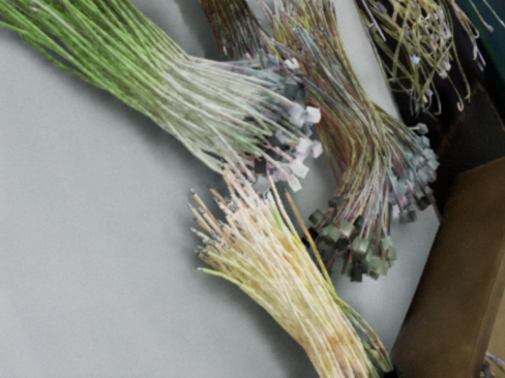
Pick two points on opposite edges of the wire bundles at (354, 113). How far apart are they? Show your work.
Physical span ≈ 12.0 cm
Opposite edges: (329, 0), (389, 267)
Span in pixels = √((389 - 329)² + (267 - 0)²) = 274 px
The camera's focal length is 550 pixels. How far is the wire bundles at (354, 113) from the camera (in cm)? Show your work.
Distance from the camera = focal length × physical span / span in pixels = 550 × 12.0 / 274 = 24.1 cm
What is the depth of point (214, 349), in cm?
20.0
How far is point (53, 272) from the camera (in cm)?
16.8
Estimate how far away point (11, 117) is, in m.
0.170
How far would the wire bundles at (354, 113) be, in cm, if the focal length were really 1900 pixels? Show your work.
Distance from the camera = focal length × physical span / span in pixels = 1900 × 12.0 / 274 = 83.2 cm
